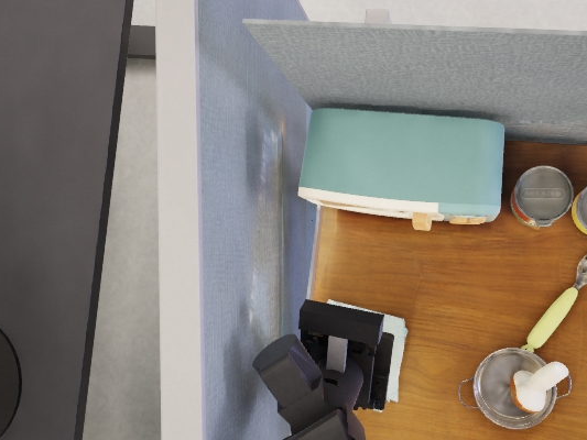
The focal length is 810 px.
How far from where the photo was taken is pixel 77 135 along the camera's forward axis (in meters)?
1.114

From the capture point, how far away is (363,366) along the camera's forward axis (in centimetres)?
93.0

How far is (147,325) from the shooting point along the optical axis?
1838 mm

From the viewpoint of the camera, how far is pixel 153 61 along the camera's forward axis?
188.9 cm

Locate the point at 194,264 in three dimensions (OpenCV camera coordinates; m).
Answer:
(-0.095, 0.043, 0.769)

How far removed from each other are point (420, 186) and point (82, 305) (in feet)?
1.610

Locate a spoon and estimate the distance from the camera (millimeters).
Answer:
(543, 329), 1003 millimeters

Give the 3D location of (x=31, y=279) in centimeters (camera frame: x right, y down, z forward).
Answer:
(-36.2, 8.3, 111.0)

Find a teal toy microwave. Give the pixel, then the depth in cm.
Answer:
[444,185], 90.9 cm

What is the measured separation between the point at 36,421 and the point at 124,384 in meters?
0.754

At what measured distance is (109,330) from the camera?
1855 mm

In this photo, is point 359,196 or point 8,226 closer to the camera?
point 359,196

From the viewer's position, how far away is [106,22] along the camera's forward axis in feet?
3.675

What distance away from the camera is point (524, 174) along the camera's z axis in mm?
959

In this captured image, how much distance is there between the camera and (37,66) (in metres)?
1.135

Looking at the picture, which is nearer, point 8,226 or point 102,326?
point 8,226

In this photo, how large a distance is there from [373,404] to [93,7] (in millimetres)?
662

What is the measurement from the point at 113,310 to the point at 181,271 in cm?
114.0

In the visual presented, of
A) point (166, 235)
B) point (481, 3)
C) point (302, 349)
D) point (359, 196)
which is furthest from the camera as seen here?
point (481, 3)

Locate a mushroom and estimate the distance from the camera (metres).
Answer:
(535,389), 0.972 metres
